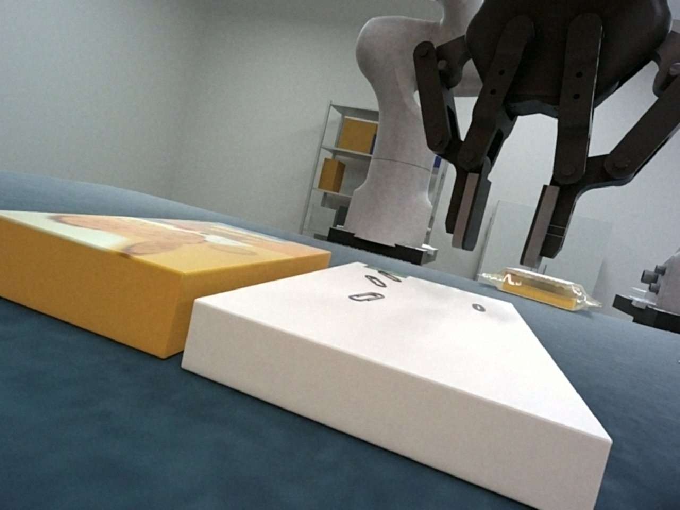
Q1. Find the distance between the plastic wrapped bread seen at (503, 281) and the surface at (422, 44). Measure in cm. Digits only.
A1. 40.4

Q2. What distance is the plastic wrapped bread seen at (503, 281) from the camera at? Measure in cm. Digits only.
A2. 54.9

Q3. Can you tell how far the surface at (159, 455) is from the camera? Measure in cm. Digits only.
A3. 8.5

